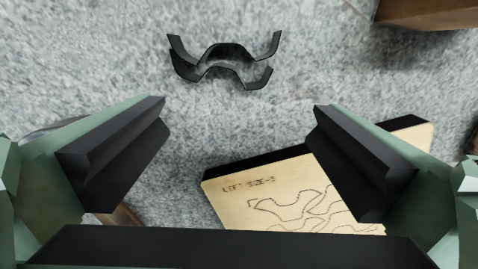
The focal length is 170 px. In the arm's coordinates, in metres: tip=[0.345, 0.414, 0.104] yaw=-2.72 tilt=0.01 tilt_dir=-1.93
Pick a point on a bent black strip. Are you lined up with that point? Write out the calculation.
Bent black strip: pixel (264, 79)
Going straight down, the gripper lands at: (238, 92)
Offset right in the picture ~ 0.017 m
Offset up in the picture ~ 0.014 m
Picture right, in the arm's axes = (cos(yaw), sin(yaw)) = (cos(-2.72), sin(-2.72)) = (-0.912, -0.409)
Picture up, in the arm's axes = (-sin(yaw), cos(yaw)) = (0.409, -0.912)
Move = offset right * picture right + offset up * picture up = 0.017 * (-0.912, -0.409) + 0.014 * (0.409, -0.912) = (-0.010, -0.020) m
Goal = tip + move = (0.345, 0.414) + (-0.010, -0.020) = (0.335, 0.394) m
Length of the move = sqrt((-0.010)**2 + (-0.020)**2) = 0.022 m
Lined up (within 0.02 m)? 0.022 >= 0.02, so no
